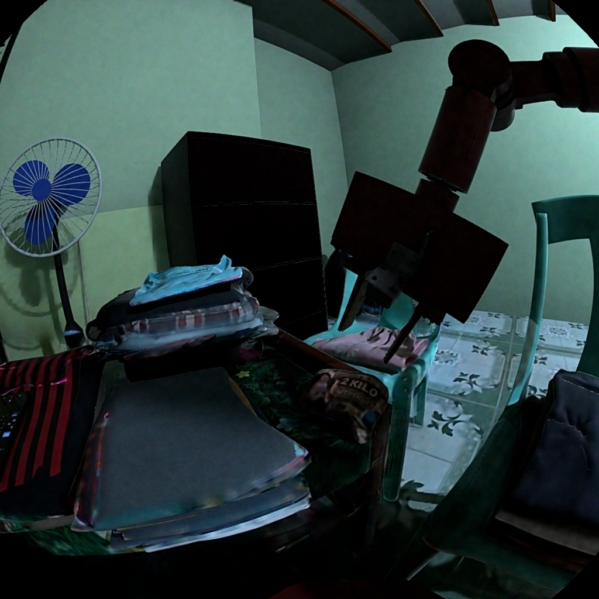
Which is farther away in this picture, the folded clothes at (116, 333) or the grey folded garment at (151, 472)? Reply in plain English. Of the folded clothes at (116, 333) and the grey folded garment at (151, 472), the more distant from the viewpoint is the folded clothes.
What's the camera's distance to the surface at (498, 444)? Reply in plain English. The distance from the camera to the surface at (498, 444) is 29.7 centimetres.
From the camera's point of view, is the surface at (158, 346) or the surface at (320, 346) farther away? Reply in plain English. Of the surface at (320, 346) and the surface at (158, 346), the one with the larger depth is the surface at (320, 346).
